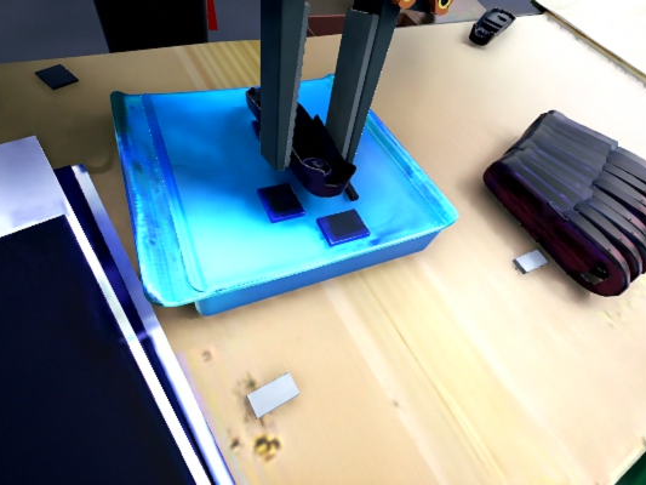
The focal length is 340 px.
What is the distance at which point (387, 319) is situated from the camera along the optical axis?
0.568 ft

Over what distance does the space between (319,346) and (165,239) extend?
8.4 centimetres

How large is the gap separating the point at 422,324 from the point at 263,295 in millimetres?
82

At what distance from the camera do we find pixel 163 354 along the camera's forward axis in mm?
140

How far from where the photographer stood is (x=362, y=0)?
0.462 feet

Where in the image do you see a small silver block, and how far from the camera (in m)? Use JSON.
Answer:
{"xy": [530, 262], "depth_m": 0.210}

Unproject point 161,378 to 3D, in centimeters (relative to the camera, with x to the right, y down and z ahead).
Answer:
(-6.6, 5.5, 13.4)

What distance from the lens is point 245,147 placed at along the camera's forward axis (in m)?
0.19

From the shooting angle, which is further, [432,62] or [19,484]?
[432,62]

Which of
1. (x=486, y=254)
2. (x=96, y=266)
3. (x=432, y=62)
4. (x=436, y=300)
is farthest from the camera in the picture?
(x=432, y=62)

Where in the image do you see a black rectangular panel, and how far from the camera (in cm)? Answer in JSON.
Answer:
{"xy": [155, 352], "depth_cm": 13.8}

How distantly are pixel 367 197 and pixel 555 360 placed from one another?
128mm

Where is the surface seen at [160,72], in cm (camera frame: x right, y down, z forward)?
(-11.8, -12.3, 23.8)

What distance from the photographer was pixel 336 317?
16.8 cm

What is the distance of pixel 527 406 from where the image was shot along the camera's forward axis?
0.542ft

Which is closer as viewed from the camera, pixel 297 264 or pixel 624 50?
pixel 297 264

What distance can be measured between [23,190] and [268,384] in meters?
0.16

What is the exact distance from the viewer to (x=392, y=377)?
6.22 inches

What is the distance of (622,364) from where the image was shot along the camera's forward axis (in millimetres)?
190
